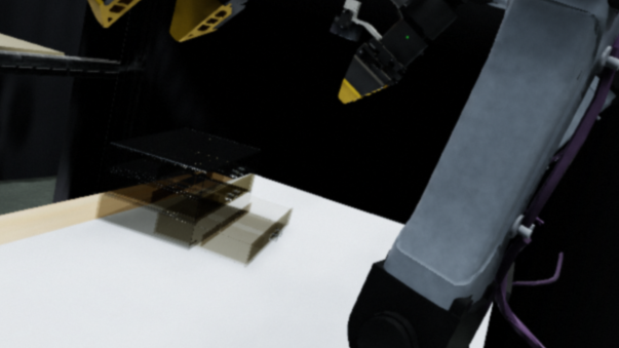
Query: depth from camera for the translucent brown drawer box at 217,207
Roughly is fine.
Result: ~0.85 metres.
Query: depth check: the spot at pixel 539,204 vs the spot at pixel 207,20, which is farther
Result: The spot at pixel 207,20.
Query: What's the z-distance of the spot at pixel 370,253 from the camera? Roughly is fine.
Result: ~0.96 metres.
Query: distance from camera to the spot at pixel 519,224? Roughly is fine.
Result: ~0.37 metres.
